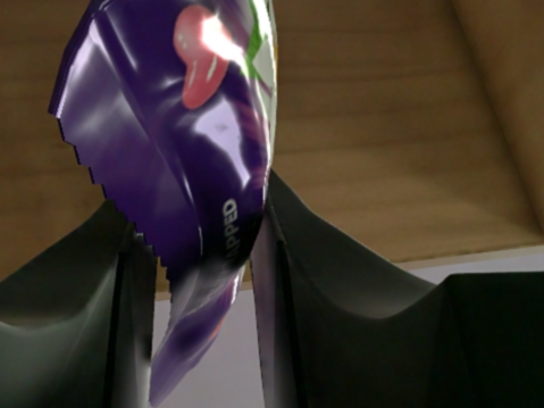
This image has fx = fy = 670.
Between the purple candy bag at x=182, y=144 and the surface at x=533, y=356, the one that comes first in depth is the surface at x=533, y=356.
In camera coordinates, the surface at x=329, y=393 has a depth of 7.3 cm.
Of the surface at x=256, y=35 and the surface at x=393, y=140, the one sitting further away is the surface at x=393, y=140.
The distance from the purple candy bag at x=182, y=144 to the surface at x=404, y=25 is 19.8 cm.
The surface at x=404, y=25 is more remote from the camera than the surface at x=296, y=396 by 18.1 cm.
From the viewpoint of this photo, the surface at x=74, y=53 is 6.4 cm away.
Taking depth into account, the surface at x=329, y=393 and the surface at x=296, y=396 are 1.5 cm apart.
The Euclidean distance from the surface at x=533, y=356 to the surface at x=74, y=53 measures 4.9 cm.
